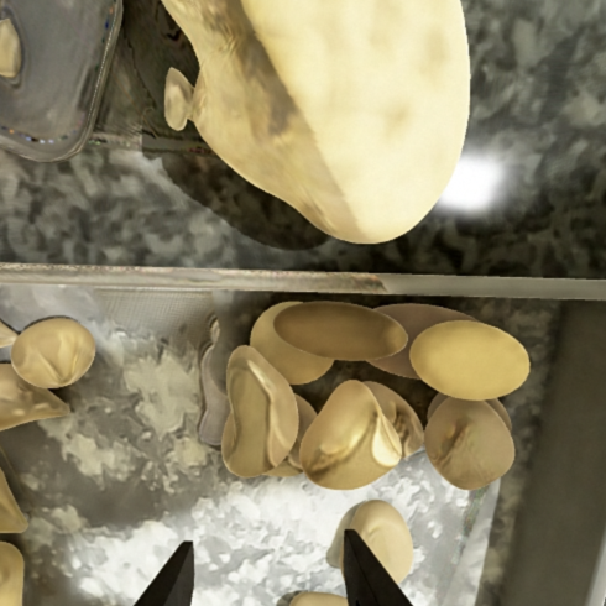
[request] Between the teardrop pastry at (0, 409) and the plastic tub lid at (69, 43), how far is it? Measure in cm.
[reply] around 16.4 cm
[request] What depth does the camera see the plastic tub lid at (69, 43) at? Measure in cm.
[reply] around 12.9 cm
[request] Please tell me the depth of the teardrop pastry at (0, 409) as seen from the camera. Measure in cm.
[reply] around 14.1 cm
